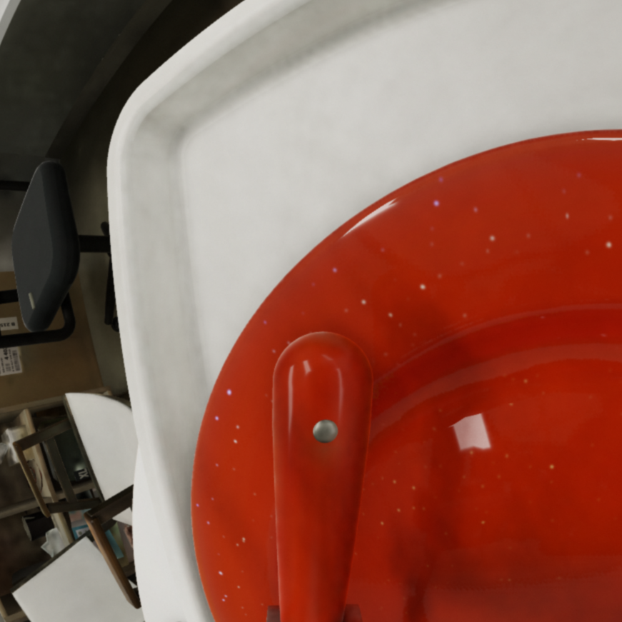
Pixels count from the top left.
Determine whether the spot at (223, 63) is positioned at a distance of less than 30 centimeters from the camera. True or false? true
Determine whether the spot at (508, 203) is positioned at a distance of less than 3.2 centimeters from the camera. True or false? false
Determine whether the spot at (286, 261) is positioned at a distance of less than 30 centimeters from the camera. True or false? true
Determine whether the spot at (263, 614) is positioned at a distance of less than 26 centimeters from the camera. True or false? true
Determine whether the spot at (370, 474) is positioned at a distance of less than 30 centimeters from the camera. True or false? true
